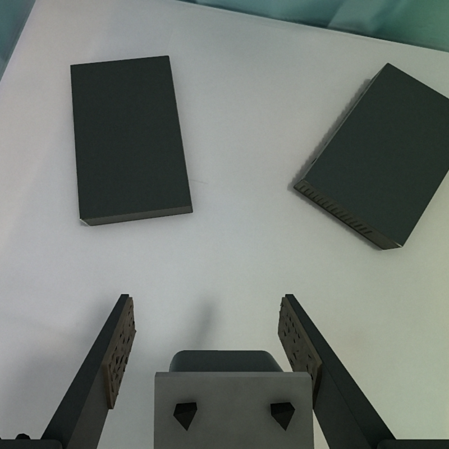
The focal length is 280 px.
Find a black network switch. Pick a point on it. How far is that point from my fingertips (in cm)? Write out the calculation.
Where the fingertips would meet: at (206, 315), depth ≈ 15.1 cm
Black network switch: at (141, 111), depth ≈ 25.9 cm
Forward = object depth − fingertip depth = 25.9 − 15.1 = 10.8 cm
Right of the fingertips ≈ -5.6 cm
Down from the fingertips ≈ -15.6 cm
Total distance = √(forward² + right² + down²) = √(10.8² + (-5.6)² + (-15.6)²) = 19.8 cm
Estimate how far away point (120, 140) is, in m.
0.252
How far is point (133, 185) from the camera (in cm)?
24.3
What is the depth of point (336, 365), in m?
0.102
